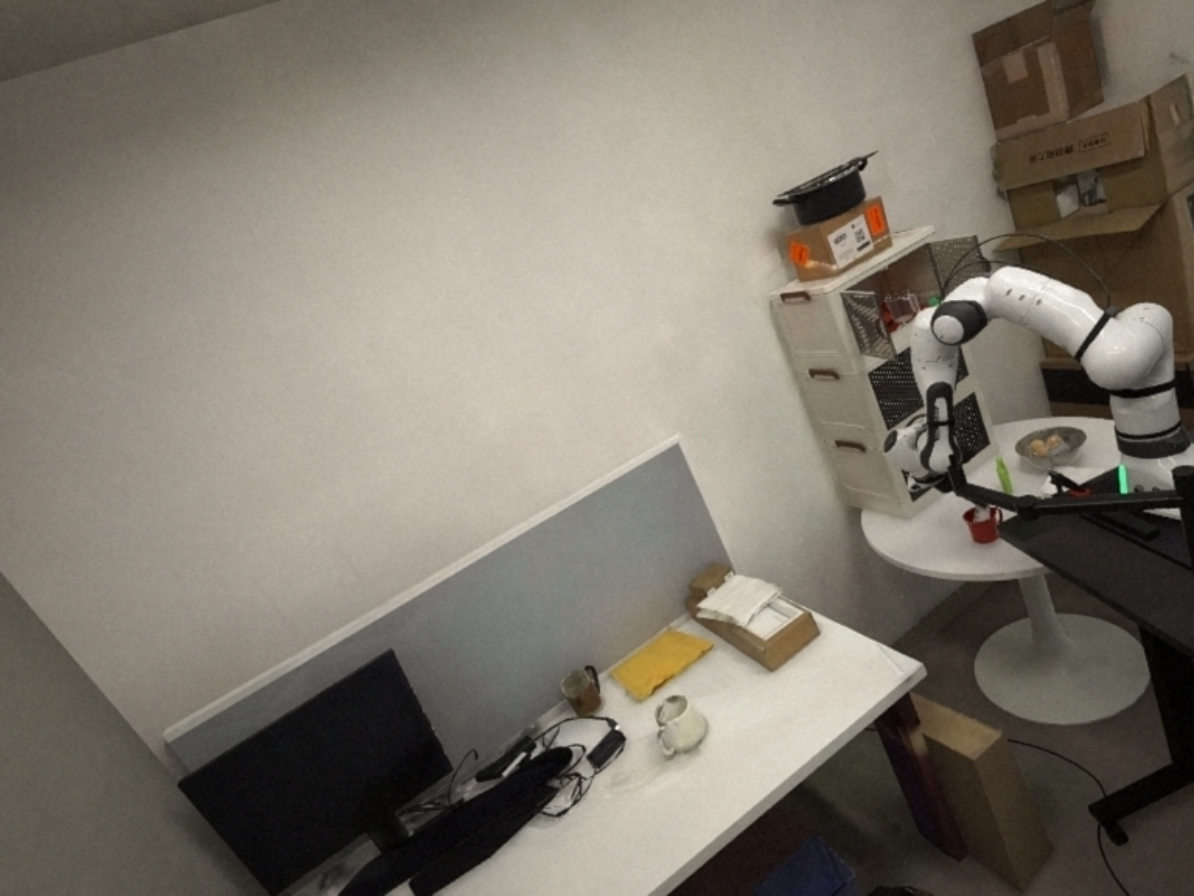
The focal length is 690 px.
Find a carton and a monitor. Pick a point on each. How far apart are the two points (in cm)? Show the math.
Carton: pixel (974, 763), depth ≈ 170.8 cm
Monitor: pixel (299, 761), depth ≈ 169.7 cm
Offset in the image plane ≈ 165.9 cm
Depth offset = 170.8 − 169.7 = 1.1 cm
Distance = √(offset in the image plane² + depth offset²) = √(165.9² + 1.1²) = 165.9 cm
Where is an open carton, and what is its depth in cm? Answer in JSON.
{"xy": [1138, 179], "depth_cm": 228.1}
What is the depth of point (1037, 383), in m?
2.924
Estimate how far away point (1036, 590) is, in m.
2.291
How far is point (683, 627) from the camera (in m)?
2.238
